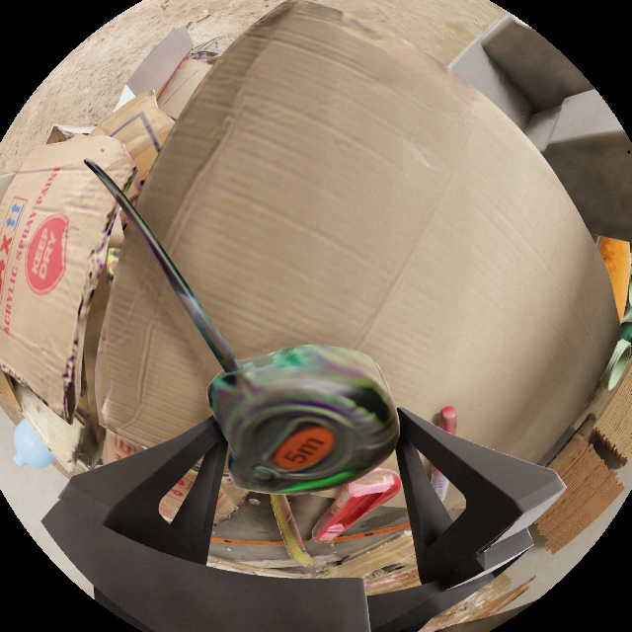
can u tell if the red utility knife seen at column 354, row 506 is left or right of gripper
Pretty sure it's right.
by how far is the red utility knife seen at column 354, row 506 above or below the gripper axis in the wrist cam image
In millimetres, please.
I'd say 109 mm down.
How far should the end effector advance along its axis to be level with the red utility knife seen at column 354, row 506? In millimetres, please.
Looks like 11 mm.
